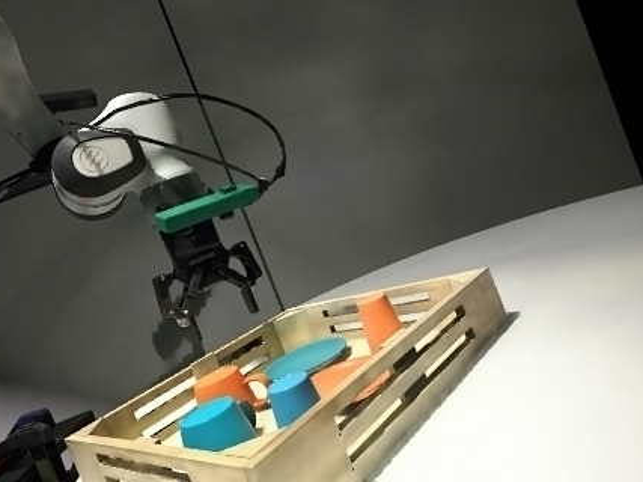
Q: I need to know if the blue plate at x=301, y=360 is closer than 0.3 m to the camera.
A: No
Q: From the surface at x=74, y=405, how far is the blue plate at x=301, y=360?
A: The actual distance between the surface at x=74, y=405 and the blue plate at x=301, y=360 is close to 1.19 m.
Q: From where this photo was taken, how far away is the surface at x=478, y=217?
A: The surface at x=478, y=217 sits 1.31 m from the camera.
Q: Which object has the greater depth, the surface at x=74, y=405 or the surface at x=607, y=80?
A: Between the surface at x=74, y=405 and the surface at x=607, y=80, the one lying at greater depth is the surface at x=74, y=405.
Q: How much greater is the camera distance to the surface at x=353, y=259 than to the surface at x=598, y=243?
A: The additional distance from the camera to the surface at x=353, y=259, beyond the surface at x=598, y=243, is 0.74 m.
